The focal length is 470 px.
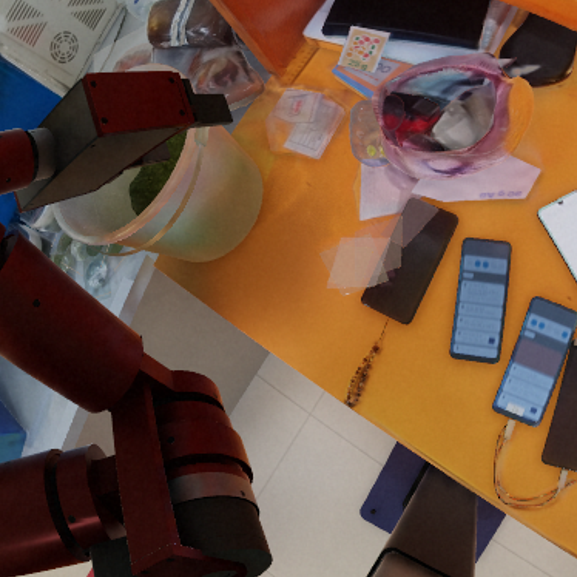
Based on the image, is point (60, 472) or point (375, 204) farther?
point (375, 204)

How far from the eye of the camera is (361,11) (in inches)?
26.79

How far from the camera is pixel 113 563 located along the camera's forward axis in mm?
249

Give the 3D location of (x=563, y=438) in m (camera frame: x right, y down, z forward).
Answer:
(0.349, 0.187, 0.501)

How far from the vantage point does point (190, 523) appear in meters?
0.240

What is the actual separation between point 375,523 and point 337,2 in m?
1.416

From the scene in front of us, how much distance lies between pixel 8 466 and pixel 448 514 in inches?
34.24

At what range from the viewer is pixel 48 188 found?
0.325 m

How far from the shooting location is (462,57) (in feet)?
1.914

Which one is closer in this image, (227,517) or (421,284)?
(227,517)

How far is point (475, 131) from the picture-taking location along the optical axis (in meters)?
0.560

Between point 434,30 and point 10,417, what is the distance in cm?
112.1

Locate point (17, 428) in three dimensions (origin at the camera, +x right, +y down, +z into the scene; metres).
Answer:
(-0.608, 0.287, 0.889)

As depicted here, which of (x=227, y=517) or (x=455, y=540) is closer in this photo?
(x=227, y=517)

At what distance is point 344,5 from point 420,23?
0.462 ft

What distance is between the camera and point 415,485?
1311 millimetres

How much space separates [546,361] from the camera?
0.528 metres
